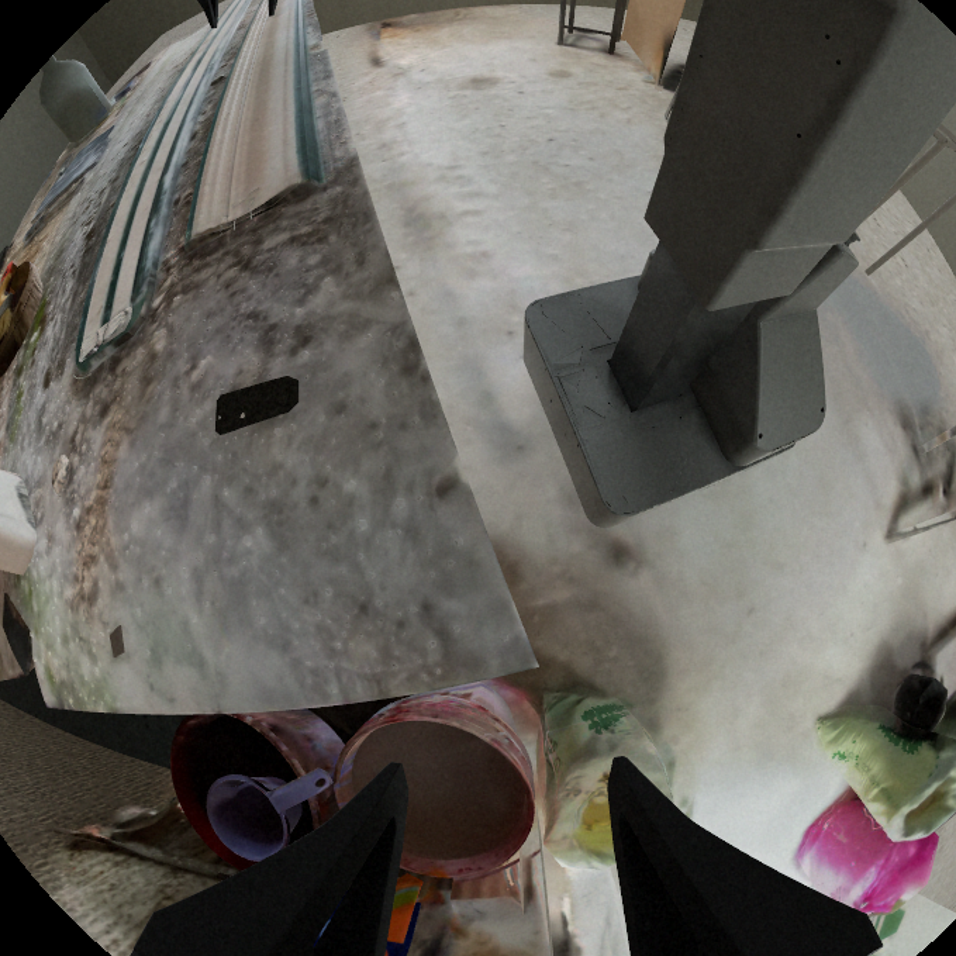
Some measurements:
**Question:** How far from the tips of my gripper is the flat black plate at (x=272, y=406)?
a. 0.259 m b. 0.477 m
**Answer:** a. 0.259 m

**Question:** In the photo, does pixel (x=55, y=490) appear to the left of the hand?
a. No b. Yes
**Answer:** b. Yes

**Question:** Is pixel (x=803, y=100) higher or lower than the gripper's aim point in the wrist camera, and by what distance?
a. up: 0.329 m b. down: 0.329 m
**Answer:** a. up: 0.329 m

**Question:** Operator question: is pixel (x=803, y=100) to the gripper's left in this view?
a. No b. Yes
**Answer:** a. No

**Question:** Please tell me if, in the camera image, the end effector must shift up or down to be aimed at pixel (x=815, y=210).
a. up b. down
**Answer:** a. up

**Question:** Tell me the up/down offset of pixel (x=55, y=490) relative to the end effector's line of sight in the wrist image.
a. down: 0.035 m b. up: 0.035 m
**Answer:** b. up: 0.035 m

